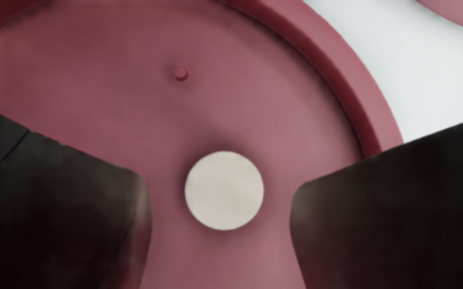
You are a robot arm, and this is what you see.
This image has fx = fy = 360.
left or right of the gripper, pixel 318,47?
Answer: Right
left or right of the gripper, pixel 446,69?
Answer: Right
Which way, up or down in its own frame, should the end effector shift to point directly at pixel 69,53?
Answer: Up
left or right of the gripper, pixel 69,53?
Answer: Left
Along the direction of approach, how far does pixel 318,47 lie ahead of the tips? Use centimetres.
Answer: Approx. 2.6 cm
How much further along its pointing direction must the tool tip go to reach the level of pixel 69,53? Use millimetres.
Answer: Approx. 38 mm
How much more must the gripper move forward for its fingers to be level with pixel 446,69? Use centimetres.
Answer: Approx. 3.9 cm
